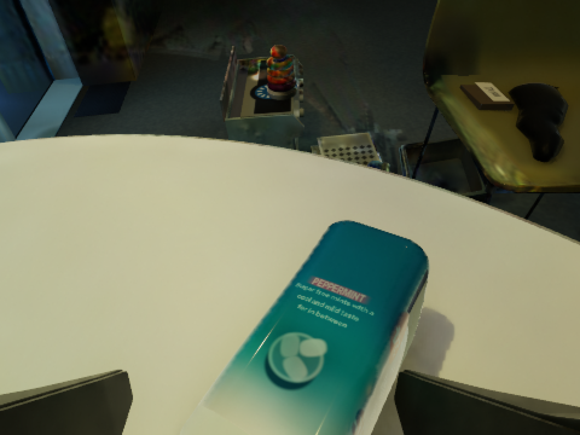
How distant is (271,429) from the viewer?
0.109m

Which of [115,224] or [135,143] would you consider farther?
[135,143]

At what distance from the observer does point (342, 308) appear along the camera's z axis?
13.2cm

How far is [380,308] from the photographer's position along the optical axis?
13.2 cm

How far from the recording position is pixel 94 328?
20.4 centimetres

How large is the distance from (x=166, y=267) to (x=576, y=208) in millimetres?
1895

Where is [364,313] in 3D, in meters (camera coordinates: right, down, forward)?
(0.021, 0.028, 0.131)

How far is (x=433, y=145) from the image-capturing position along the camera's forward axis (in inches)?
75.75

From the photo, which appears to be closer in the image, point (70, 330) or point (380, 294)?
point (380, 294)

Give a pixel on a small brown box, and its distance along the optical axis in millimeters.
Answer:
[493, 99], 958 millimeters

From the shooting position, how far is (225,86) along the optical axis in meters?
1.679

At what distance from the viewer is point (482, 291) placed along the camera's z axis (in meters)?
0.204

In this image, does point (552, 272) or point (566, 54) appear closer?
point (552, 272)

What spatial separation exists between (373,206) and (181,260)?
108mm

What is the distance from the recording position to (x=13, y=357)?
0.196 metres

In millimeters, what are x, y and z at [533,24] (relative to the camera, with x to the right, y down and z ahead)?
(534, -423, 1004)

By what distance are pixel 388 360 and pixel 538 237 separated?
0.444 feet

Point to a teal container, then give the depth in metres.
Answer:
[295,372], 0.119 metres

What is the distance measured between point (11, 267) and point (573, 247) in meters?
0.286
